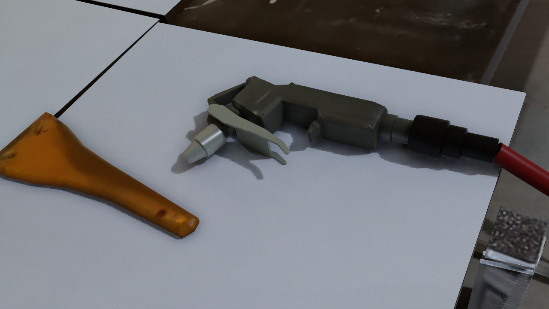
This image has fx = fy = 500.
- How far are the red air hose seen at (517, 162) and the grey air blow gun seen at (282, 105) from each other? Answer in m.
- About 0.134 meters.
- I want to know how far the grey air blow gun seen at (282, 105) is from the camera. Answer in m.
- About 0.306 meters.
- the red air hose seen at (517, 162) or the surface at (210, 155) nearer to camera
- The red air hose seen at (517, 162).
